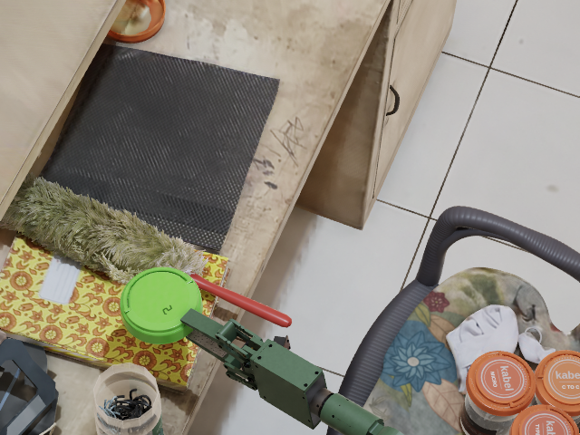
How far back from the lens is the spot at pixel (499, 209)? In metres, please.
Estimated at 3.91 metres.

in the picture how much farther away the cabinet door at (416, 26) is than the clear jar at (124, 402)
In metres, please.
Roughly 0.92 metres.

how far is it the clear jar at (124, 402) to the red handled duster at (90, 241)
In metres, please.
Roughly 0.26 metres in a straight line.

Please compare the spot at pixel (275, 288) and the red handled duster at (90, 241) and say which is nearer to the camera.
The red handled duster at (90, 241) sits closer.

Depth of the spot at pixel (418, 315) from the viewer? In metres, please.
I'd say 3.20 metres.

